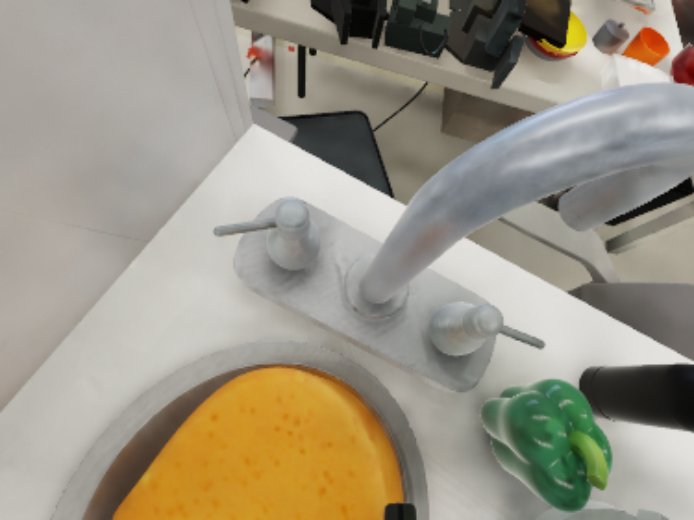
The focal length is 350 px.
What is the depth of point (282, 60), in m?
1.328
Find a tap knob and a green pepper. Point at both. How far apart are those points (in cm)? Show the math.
Tap knob: at (446, 328), depth ≈ 17.5 cm
Green pepper: at (545, 415), depth ≈ 15.4 cm
Gap in the image plane ≈ 5.2 cm
Depth gap = 17.5 - 15.4 = 2.1 cm
Distance = √(gap in the image plane² + depth gap²) = √(5.2² + 2.1²) = 5.6 cm
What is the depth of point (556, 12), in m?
0.704
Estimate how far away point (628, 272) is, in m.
1.405
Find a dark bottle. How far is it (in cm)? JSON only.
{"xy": [693, 408], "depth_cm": 15.9}
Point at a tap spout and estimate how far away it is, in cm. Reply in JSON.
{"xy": [606, 150], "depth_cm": 7.5}
